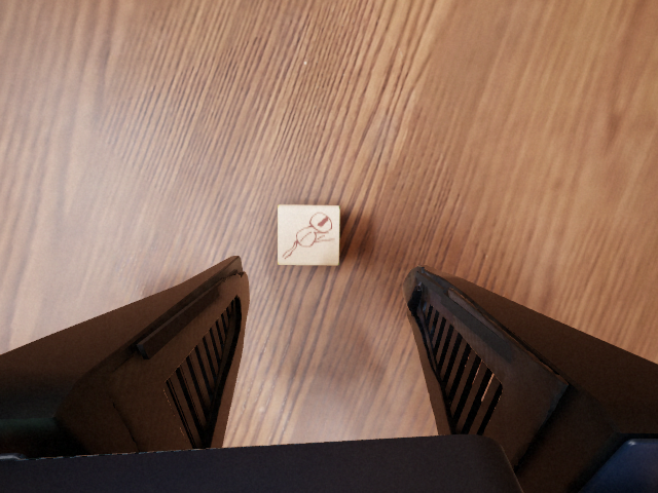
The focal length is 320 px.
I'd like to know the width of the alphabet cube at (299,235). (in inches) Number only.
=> 1.2
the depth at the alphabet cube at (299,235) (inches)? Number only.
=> 6.2
